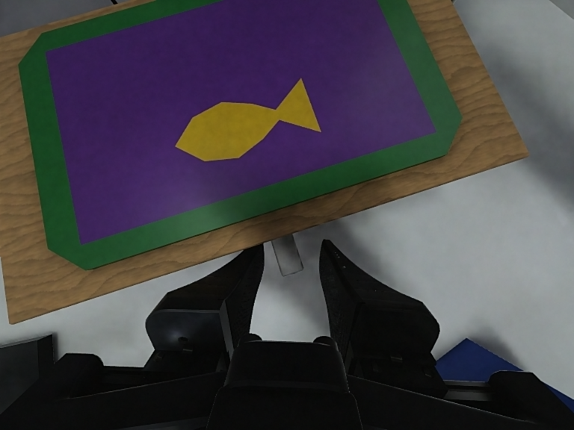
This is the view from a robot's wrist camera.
<question>How far should the hand move laterally to line up with the point at 404,288? Answer in a sentence.</question>
<answer>I'd say 11.3 centimeters to the right.</answer>
<question>How far should the hand move laterally to line up with the point at 507,324? Answer in a sentence.</question>
<answer>I'd say 21.0 centimeters to the right.</answer>
<question>How far should the hand move laterally to line up with the point at 476,337? Answer in a sentence.</question>
<answer>I'd say 17.9 centimeters to the right.</answer>
<question>For the hand to aim right at the point at 507,324, up or down according to its camera? Tell me briefly.</question>
<answer>Direction: down.</answer>
